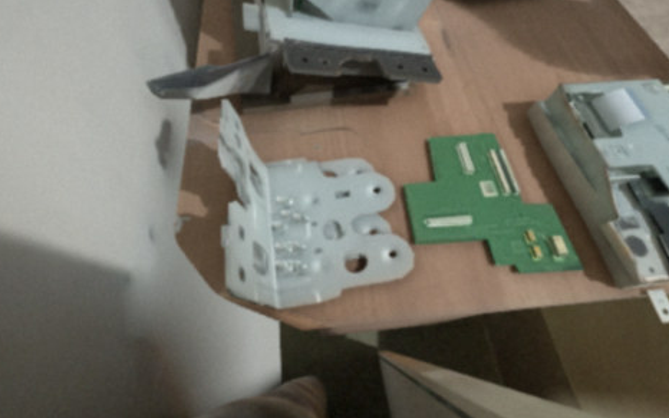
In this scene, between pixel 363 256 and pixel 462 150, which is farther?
pixel 462 150

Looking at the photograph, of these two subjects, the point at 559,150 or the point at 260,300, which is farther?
the point at 559,150

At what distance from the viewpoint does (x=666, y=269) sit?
0.179 metres

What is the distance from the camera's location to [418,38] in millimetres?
244

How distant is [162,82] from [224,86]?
0.139ft

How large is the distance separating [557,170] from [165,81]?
0.964 feet

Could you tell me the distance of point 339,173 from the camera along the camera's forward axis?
218mm

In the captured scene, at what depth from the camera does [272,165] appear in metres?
0.219

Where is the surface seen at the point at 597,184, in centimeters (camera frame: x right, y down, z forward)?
(17.2, -1.6, 19.9)

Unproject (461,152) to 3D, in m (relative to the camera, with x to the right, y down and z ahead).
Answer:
(0.095, -0.042, 0.225)

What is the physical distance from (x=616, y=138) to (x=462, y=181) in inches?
3.90

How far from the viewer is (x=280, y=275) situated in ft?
0.597

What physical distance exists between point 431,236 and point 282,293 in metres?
0.104

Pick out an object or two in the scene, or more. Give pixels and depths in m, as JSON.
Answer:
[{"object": "green circuit board", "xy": [468, 180], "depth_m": 0.218}, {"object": "mounting bracket", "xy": [319, 203], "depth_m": 0.203}]

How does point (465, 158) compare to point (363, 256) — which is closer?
point (363, 256)

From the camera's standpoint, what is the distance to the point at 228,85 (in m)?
0.213

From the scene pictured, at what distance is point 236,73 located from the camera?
208mm

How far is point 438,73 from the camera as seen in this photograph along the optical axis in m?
0.215
